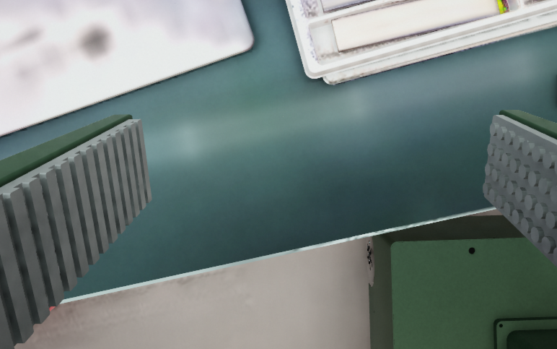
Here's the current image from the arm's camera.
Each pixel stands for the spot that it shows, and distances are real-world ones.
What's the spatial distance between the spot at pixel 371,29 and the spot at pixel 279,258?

approximately 847mm

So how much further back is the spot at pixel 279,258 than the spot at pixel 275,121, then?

approximately 763mm

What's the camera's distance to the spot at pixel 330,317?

approximately 1080mm

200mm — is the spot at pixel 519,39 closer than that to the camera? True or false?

false

